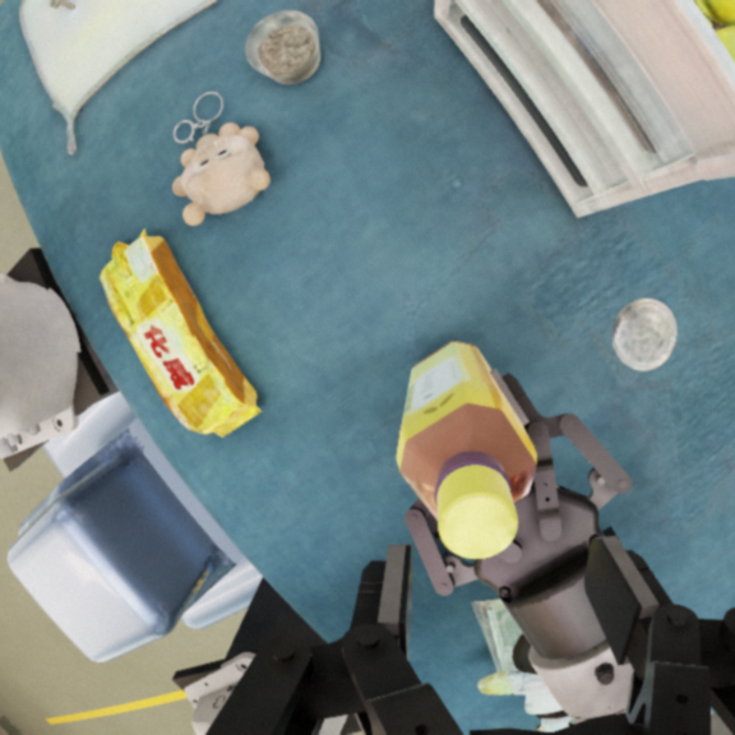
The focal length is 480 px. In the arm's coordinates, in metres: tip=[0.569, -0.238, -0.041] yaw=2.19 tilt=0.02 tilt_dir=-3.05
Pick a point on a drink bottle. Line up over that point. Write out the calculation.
Drink bottle: pixel (476, 415)
Spot straight below the gripper: (490, 519)
Error right in the image ≈ -0.001 m
Error up in the image ≈ 0.024 m
Image right, in the arm's axes = (cos(yaw), sin(yaw)) = (cos(2.19), sin(2.19)) = (-0.580, 0.814)
Image up, in the arm's axes = (-sin(yaw), cos(yaw)) = (-0.814, -0.580)
Move = error right × image right + error up × image up = -0.001 × (-0.580, 0.814) + 0.024 × (-0.814, -0.580) = (-0.019, -0.015) m
Target = tip + move = (0.569, -0.238) + (-0.019, -0.015) = (0.550, -0.253) m
Length of the move = √((-0.019)² + (-0.015)²) = 0.024 m
Lined up to begin with (within 0.02 m)? 0.024 ≥ 0.02, so no
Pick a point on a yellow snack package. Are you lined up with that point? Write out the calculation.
Yellow snack package: pixel (160, 285)
Spot straight below the gripper: (490, 519)
Error right in the image ≈ -0.234 m
Error up in the image ≈ 0.081 m
Image right, in the arm's axes = (cos(yaw), sin(yaw)) = (cos(2.19), sin(2.19)) = (-0.580, 0.814)
Image up, in the arm's axes = (-sin(yaw), cos(yaw)) = (-0.814, -0.580)
Move = error right × image right + error up × image up = -0.234 × (-0.580, 0.814) + 0.081 × (-0.814, -0.580) = (0.070, -0.237) m
Target = tip + move = (0.569, -0.238) + (0.070, -0.237) = (0.639, -0.475) m
Length of the move = √(0.070² + (-0.237)²) = 0.247 m
Lined up (within 0.02 m)? 0.247 ≥ 0.02, so no
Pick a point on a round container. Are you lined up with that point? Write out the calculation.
Round container: pixel (294, 52)
Spot straight below the gripper: (490, 519)
Error right in the image ≈ -0.127 m
Error up in the image ≈ 0.263 m
Image right, in the arm's axes = (cos(yaw), sin(yaw)) = (cos(2.19), sin(2.19)) = (-0.580, 0.814)
Image up, in the arm's axes = (-sin(yaw), cos(yaw)) = (-0.814, -0.580)
Move = error right × image right + error up × image up = -0.127 × (-0.580, 0.814) + 0.263 × (-0.814, -0.580) = (-0.140, -0.256) m
Target = tip + move = (0.569, -0.238) + (-0.140, -0.256) = (0.429, -0.494) m
Length of the move = √((-0.140)² + (-0.256)²) = 0.292 m
Lined up (within 0.02 m)? 0.292 ≥ 0.02, so no
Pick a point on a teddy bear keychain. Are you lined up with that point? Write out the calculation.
Teddy bear keychain: pixel (209, 174)
Spot straight below the gripper: (490, 519)
Error right in the image ≈ -0.180 m
Error up in the image ≈ 0.161 m
Image right, in the arm's axes = (cos(yaw), sin(yaw)) = (cos(2.19), sin(2.19)) = (-0.580, 0.814)
Image up, in the arm's axes = (-sin(yaw), cos(yaw)) = (-0.814, -0.580)
Move = error right × image right + error up × image up = -0.180 × (-0.580, 0.814) + 0.161 × (-0.814, -0.580) = (-0.027, -0.240) m
Target = tip + move = (0.569, -0.238) + (-0.027, -0.240) = (0.542, -0.478) m
Length of the move = √((-0.027)² + (-0.240)²) = 0.242 m
Lined up (within 0.02 m)? 0.242 ≥ 0.02, so no
